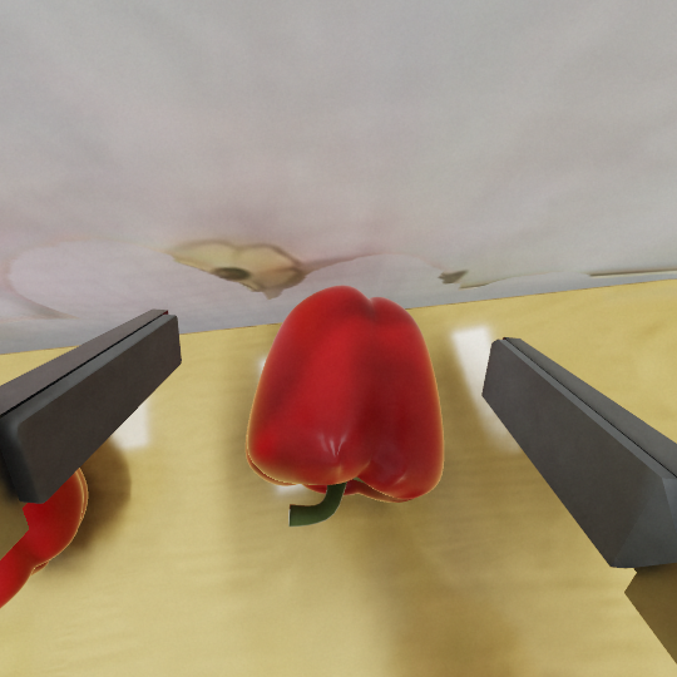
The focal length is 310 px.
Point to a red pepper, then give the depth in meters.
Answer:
(357, 409), 0.089 meters

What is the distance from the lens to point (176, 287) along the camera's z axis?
5.17 inches

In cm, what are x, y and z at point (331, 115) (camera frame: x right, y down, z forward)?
(-0.2, -4.5, 5.7)

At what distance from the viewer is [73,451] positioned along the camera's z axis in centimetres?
4.8

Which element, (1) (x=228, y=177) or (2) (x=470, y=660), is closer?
(1) (x=228, y=177)

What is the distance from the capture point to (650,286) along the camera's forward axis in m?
0.182

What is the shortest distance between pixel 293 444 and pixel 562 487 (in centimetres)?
5.9

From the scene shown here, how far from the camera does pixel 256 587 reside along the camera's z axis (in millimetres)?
154

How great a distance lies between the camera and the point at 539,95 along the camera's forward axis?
2.35 inches

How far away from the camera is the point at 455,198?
0.096m

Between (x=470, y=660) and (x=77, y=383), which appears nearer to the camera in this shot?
(x=77, y=383)

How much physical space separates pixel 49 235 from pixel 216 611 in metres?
0.174

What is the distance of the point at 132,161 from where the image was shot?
0.062 meters

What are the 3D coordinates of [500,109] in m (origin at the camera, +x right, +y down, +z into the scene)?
(0.033, -0.048, 0.062)

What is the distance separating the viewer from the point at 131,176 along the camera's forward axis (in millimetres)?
67

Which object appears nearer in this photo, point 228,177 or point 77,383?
point 77,383

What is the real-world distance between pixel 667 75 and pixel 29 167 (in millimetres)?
133

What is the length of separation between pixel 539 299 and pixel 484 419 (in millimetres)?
74
